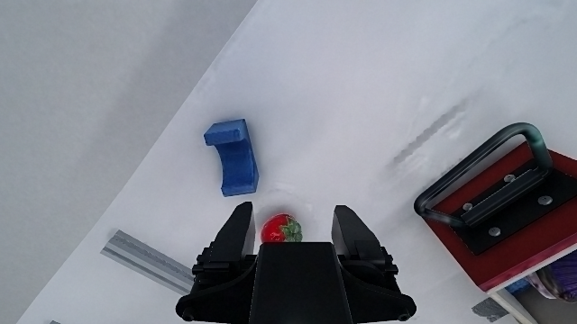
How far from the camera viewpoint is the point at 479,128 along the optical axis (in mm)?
227

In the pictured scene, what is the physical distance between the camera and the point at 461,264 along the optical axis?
0.21m

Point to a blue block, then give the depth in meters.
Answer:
(231,147), 0.224 meters

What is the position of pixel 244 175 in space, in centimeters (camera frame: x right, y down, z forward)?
(-3.9, 1.3, 22.8)

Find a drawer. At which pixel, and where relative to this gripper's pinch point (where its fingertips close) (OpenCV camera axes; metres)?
(499, 224), offset (0.164, 0.012, 0.033)

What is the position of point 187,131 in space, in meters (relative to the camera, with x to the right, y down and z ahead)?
(-0.092, -0.027, 0.230)

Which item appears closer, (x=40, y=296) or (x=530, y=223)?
(x=530, y=223)

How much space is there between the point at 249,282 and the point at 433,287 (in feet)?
1.01

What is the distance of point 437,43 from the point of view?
0.20 meters

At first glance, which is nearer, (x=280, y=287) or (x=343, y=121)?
(x=280, y=287)

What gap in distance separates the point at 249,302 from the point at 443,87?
217mm

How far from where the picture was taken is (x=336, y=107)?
0.722ft

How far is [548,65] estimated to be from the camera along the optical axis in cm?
20.4

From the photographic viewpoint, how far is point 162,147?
0.24 meters

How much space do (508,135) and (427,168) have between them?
7.3cm

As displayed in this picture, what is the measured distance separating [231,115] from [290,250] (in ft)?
0.52

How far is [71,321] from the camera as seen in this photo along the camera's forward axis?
34.8cm

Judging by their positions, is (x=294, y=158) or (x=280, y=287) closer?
(x=280, y=287)

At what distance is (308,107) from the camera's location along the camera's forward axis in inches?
8.67
